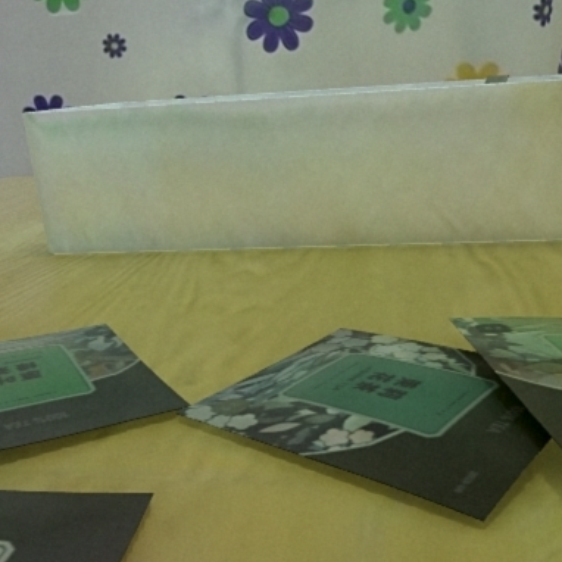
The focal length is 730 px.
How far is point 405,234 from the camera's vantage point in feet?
1.241

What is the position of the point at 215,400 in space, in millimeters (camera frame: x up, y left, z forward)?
(-33, 18, 202)

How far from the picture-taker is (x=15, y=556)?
0.136 metres

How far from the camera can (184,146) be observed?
1.246 feet

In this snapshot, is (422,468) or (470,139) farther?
(470,139)

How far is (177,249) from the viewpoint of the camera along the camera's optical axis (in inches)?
15.68

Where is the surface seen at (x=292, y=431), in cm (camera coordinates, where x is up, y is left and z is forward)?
(-3.7, -0.3, 18.0)

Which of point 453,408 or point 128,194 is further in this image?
point 128,194

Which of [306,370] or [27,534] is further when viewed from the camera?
[306,370]

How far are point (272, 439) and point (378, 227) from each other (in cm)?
21.8

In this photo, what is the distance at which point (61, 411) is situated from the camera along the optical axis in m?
0.197

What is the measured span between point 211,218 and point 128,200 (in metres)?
0.046

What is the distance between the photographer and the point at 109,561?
13.6 centimetres

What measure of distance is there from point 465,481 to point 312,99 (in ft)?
0.818

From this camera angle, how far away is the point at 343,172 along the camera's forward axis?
373mm

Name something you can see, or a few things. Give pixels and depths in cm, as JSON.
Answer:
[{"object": "white tea caddy", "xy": [543, 140], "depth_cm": 35.5}, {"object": "tea bag", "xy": [375, 430], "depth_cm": 17.5}]

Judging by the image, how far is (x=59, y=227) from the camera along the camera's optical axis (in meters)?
0.403

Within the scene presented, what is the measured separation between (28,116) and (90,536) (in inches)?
11.63
